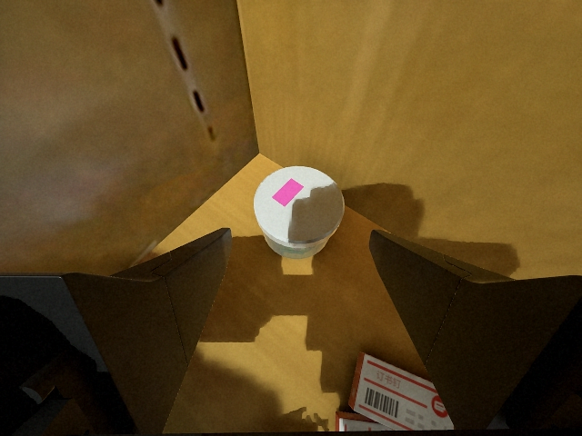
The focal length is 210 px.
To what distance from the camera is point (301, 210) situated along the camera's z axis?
134 millimetres

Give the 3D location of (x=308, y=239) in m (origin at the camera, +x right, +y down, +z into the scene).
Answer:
(0.010, 0.013, 0.126)

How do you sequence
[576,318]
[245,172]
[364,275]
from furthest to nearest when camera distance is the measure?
[245,172] → [364,275] → [576,318]

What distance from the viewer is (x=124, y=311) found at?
4.5 centimetres

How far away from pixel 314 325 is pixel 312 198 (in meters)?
0.084

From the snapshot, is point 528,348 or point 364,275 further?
point 364,275

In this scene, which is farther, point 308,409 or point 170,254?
point 308,409

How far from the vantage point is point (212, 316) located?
14.3cm

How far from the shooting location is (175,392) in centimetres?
6.6

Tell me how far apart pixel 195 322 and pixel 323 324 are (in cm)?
9.3

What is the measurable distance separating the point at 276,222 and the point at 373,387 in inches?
4.20

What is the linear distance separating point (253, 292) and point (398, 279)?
0.325 feet

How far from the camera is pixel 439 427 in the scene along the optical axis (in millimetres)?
111

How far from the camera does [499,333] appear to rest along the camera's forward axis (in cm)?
5.0

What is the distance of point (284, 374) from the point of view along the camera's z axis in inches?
5.09

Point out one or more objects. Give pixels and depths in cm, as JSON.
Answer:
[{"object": "white lidded jar", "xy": [290, 219], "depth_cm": 13.1}]

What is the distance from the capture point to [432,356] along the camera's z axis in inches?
2.76

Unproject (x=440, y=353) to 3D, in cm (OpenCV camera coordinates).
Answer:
(4.7, 4.2, 6.7)
